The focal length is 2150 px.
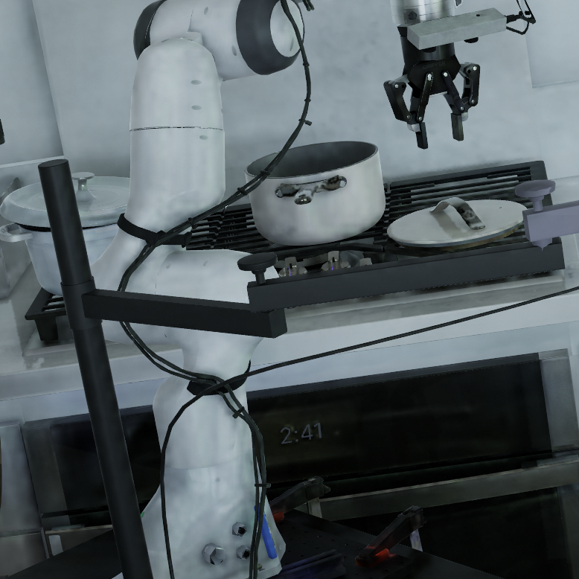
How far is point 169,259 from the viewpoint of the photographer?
97.47 inches

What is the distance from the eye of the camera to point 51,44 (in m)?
3.438

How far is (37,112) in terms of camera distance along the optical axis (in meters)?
3.498

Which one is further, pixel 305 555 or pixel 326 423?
pixel 326 423

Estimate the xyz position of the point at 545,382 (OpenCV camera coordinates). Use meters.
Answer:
(0.347, 0.125, 2.894)

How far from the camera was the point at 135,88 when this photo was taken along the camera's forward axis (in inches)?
98.09

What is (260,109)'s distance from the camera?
3447 millimetres

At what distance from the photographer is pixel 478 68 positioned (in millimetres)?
3009

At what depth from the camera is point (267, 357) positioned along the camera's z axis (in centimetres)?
290.1

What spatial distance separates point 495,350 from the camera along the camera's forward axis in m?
2.917

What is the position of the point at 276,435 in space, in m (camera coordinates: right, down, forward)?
(-0.018, 0.201, 2.941)

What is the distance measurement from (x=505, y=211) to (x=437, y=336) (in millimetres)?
269

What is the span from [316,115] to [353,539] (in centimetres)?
96.1

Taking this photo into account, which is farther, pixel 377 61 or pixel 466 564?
pixel 377 61

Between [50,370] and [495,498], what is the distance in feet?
2.084

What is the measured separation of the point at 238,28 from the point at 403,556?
26.39 inches

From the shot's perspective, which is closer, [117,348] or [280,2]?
[280,2]
